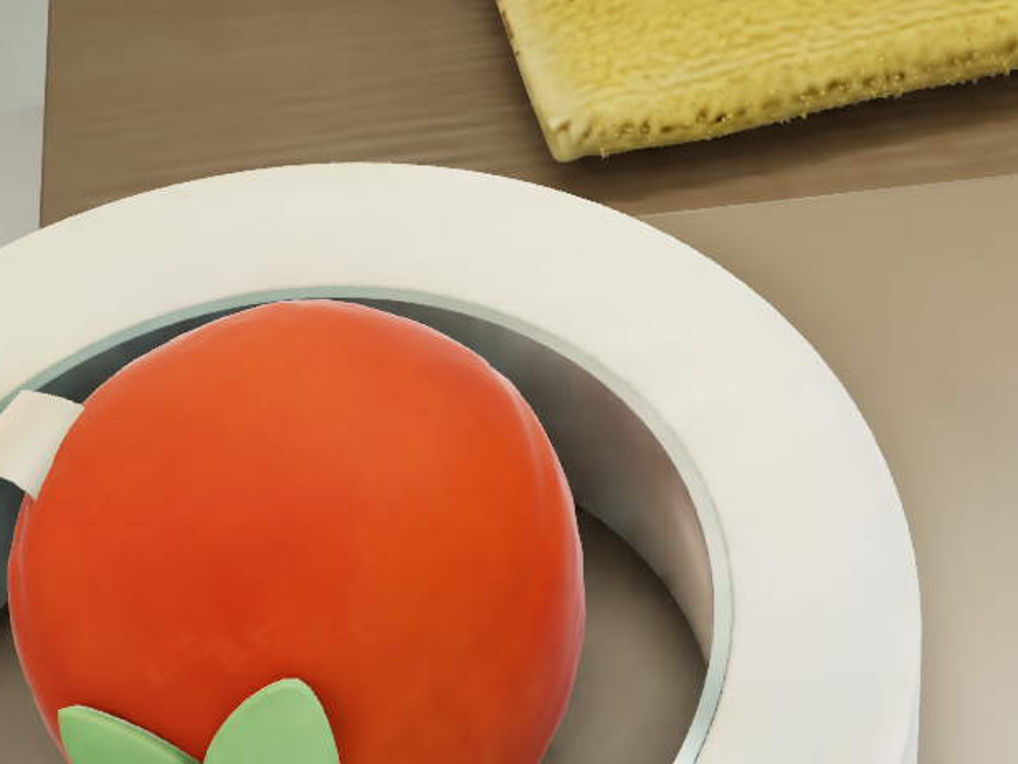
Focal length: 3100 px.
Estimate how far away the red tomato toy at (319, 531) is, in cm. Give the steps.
True span ≈ 4.8 cm
Edges: (14, 531), (578, 531)
Span in pixels = 578 − 14 = 564 px
Depth = focal length × true span / span in pixels = 3100 × 4.8 / 564 = 26.4 cm
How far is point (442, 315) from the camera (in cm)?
30.5
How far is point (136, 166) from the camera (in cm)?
53.2
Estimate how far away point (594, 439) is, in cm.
30.6
